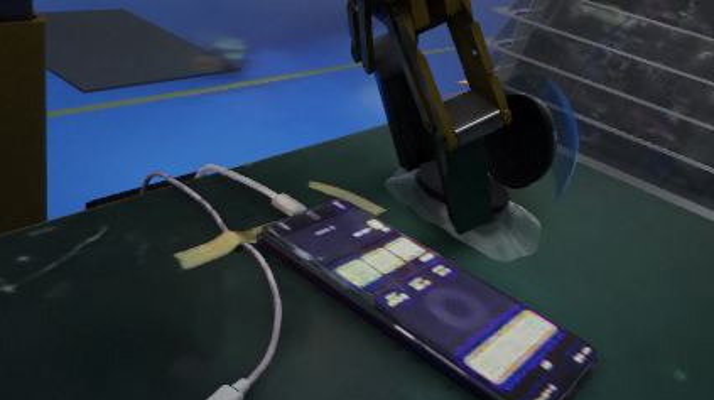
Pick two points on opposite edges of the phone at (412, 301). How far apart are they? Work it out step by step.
Actual size ~ 15.5 cm
Edges: (275, 221), (569, 394)
Size in the image = sqrt((569 - 275)**2 + (394 - 221)**2) = 341 px
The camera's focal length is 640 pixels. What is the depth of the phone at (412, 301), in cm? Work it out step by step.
Depth = focal length * actual size / size in the image = 640 * 15.5 / 341 = 29.1 cm
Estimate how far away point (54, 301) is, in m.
0.259
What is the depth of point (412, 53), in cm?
28.8
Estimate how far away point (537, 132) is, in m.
0.376
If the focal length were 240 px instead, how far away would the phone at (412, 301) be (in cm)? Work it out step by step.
Depth = focal length * actual size / size in the image = 240 * 15.5 / 341 = 10.9 cm
